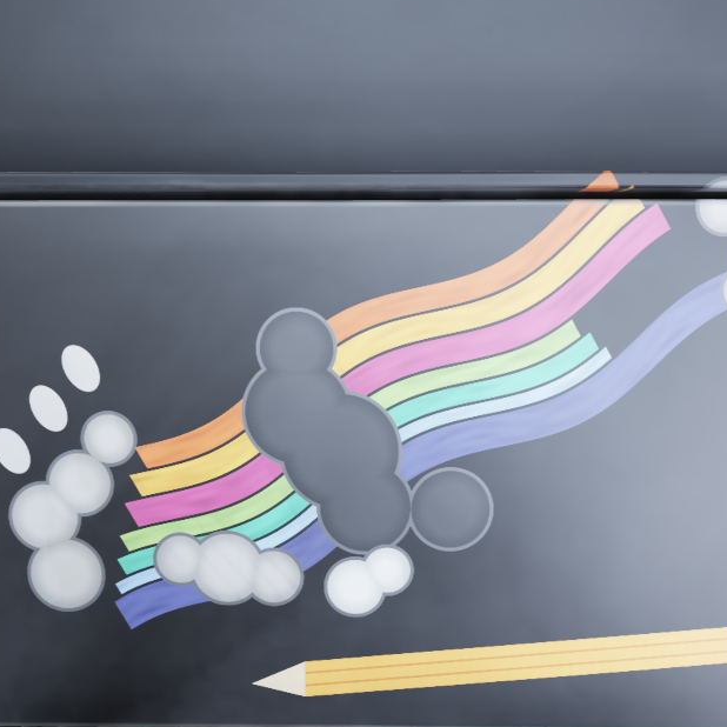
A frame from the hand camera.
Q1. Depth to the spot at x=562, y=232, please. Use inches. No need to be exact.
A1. 5 inches.

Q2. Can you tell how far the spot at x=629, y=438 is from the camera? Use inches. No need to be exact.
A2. 5 inches.

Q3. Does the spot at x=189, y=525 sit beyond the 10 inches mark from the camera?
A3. No.

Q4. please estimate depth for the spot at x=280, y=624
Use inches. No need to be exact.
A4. 5 inches.

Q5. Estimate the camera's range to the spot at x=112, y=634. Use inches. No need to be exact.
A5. 5 inches.

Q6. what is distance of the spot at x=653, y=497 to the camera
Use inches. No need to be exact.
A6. 5 inches.

